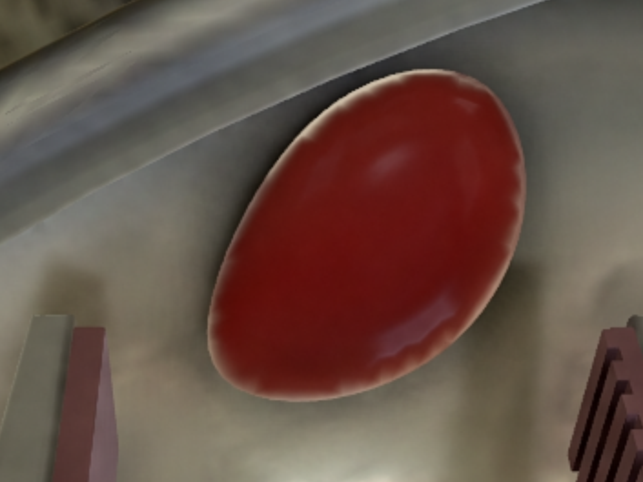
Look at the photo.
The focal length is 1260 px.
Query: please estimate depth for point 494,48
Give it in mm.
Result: 155
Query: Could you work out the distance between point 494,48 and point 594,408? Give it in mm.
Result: 50
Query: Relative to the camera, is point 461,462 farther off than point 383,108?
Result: yep
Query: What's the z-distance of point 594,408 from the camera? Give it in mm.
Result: 127
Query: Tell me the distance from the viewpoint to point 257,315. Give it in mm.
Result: 149
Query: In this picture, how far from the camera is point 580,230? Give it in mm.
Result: 163
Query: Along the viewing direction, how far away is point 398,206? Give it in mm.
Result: 144
